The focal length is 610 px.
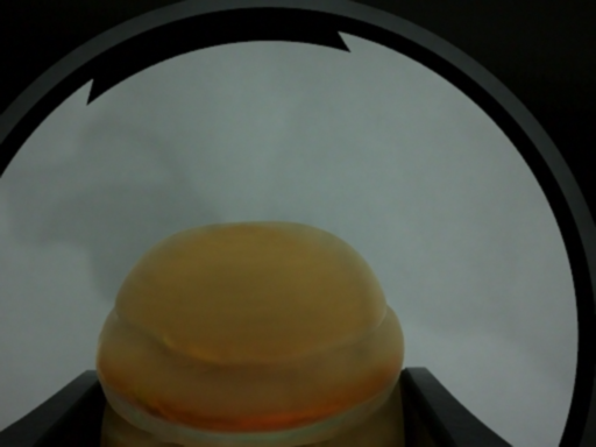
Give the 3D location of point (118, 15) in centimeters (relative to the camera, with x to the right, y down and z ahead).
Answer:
(-0.5, -0.6, 1.7)

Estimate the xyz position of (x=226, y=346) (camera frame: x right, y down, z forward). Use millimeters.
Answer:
(-12, 20, 100)

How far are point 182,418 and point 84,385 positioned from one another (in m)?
0.027

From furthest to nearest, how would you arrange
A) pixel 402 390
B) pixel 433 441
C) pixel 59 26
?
1. pixel 402 390
2. pixel 433 441
3. pixel 59 26

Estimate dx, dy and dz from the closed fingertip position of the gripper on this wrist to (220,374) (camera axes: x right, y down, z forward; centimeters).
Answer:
(-0.5, -1.5, -2.8)

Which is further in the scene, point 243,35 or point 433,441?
point 433,441

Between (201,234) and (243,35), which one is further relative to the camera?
(201,234)

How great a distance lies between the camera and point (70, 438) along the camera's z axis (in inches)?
3.97

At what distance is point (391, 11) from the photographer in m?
0.017

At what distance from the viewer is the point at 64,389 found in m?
0.114

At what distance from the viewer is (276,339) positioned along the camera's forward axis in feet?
0.329

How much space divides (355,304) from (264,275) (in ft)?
0.053

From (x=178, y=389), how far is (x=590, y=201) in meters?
0.092

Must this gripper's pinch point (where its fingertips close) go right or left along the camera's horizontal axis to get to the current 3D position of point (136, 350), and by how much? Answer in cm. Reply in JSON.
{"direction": "left", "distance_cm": 1.9}

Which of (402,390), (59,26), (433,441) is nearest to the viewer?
(59,26)

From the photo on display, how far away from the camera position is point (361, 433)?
0.109 m

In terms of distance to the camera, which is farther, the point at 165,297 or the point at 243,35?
the point at 165,297

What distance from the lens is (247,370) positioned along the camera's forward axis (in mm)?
101

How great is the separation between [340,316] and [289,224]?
20mm

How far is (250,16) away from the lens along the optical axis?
17 millimetres

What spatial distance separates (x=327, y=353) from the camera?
4.02 inches

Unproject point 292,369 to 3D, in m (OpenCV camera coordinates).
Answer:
(-0.001, 0.024, 0.101)

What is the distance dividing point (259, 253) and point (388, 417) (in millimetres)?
40

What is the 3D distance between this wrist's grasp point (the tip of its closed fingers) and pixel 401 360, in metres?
0.035

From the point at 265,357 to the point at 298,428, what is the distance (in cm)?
1.3

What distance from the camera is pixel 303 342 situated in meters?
0.100
